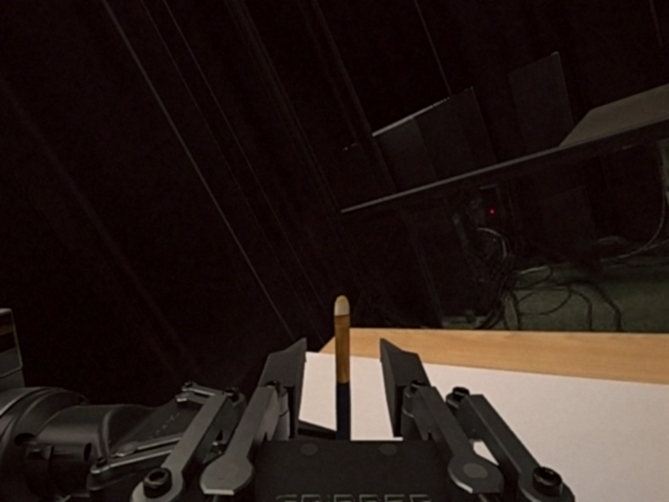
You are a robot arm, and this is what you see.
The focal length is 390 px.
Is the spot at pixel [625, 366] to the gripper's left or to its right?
Right
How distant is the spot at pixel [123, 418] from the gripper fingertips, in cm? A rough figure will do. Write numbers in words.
Fourteen centimetres
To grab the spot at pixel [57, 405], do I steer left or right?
Left
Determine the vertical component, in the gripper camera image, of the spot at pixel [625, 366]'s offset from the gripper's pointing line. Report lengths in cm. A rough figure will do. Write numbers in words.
Down by ten centimetres
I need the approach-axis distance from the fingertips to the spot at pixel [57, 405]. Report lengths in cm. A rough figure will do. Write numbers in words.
Four centimetres
